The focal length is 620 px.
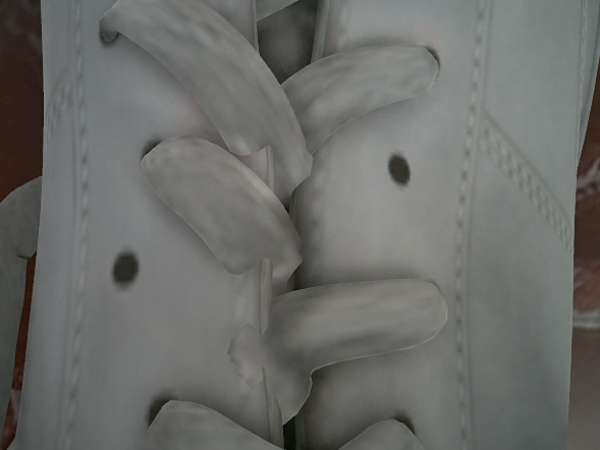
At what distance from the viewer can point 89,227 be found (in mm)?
63

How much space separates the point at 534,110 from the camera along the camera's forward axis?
0.09 meters

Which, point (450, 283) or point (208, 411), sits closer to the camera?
point (208, 411)

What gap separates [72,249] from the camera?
2.51 inches

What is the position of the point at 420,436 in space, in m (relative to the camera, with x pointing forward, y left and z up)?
(0.057, -0.011, -0.020)

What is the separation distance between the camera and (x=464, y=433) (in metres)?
0.06

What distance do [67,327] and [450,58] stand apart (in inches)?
2.04

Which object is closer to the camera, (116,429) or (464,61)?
(116,429)

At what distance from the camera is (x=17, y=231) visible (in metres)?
0.09

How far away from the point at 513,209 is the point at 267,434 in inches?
1.94

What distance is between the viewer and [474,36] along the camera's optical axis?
0.247 ft

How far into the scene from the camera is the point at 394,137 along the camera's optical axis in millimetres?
66

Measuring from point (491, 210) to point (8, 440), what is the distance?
0.13 m

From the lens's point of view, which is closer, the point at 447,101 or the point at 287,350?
the point at 287,350

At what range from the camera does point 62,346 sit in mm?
61

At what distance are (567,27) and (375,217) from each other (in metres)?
0.05

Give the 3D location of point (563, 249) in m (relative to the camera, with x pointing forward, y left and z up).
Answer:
(0.092, -0.040, -0.004)

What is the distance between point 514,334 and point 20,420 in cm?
6.0

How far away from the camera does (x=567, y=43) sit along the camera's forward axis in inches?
3.63

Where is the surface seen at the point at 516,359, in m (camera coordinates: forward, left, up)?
(0.076, -0.027, -0.017)

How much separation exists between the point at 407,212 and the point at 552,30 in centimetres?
4.3
